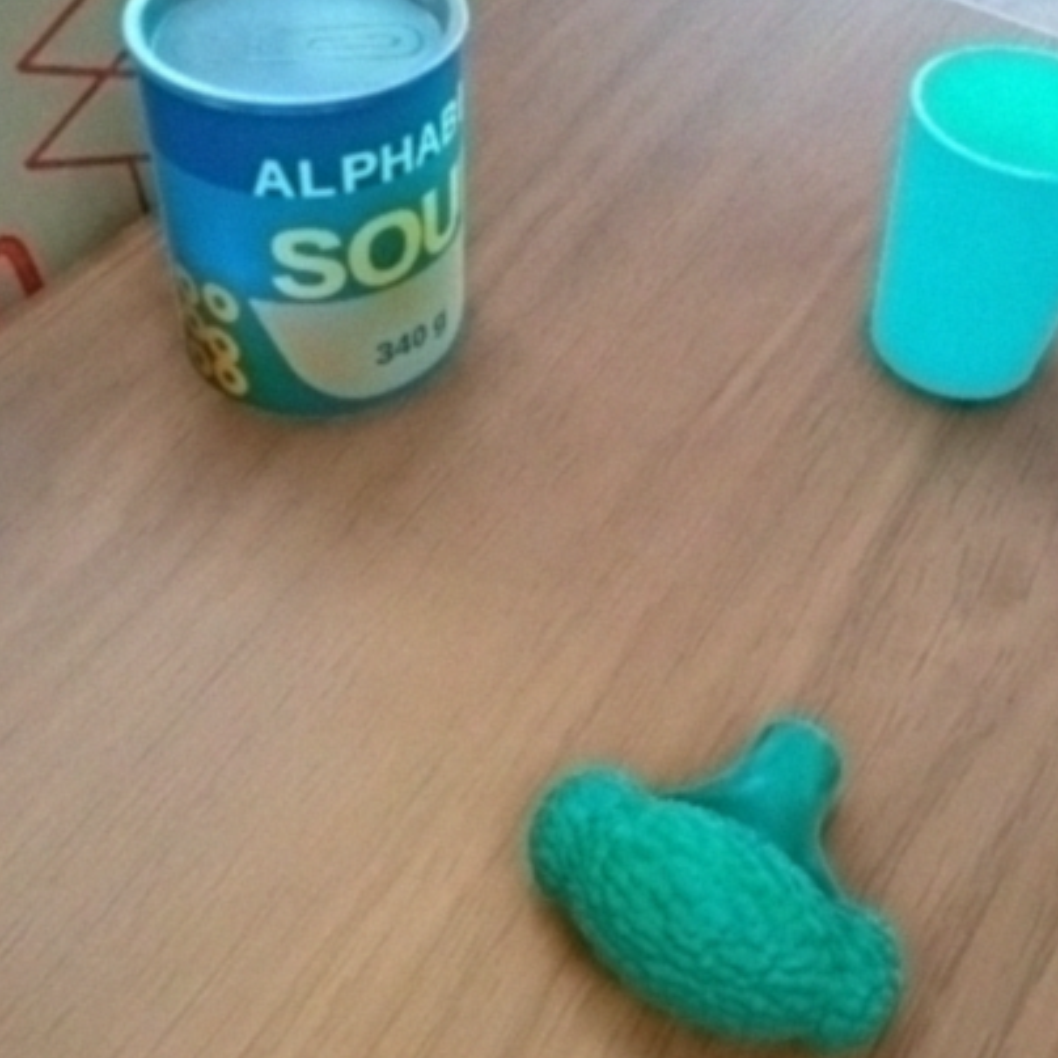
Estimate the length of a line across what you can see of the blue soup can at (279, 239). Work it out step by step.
Real size ≈ 6.0 cm
Edges: (168, 246), (462, 229)
Size in the image = √((462 − 168)² + (246 − 229)²) = 294 px
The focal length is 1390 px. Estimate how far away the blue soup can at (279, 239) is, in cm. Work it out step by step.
Distance = focal length × real size ÷ size in the image = 1390 × 6.0 ÷ 294 = 28.4 cm
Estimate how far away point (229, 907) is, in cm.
22.1
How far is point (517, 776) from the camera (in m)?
0.240
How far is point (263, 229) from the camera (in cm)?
26.5
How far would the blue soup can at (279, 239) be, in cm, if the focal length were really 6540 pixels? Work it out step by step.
Distance = focal length × real size ÷ size in the image = 6540 × 6.0 ÷ 294 = 133.5 cm
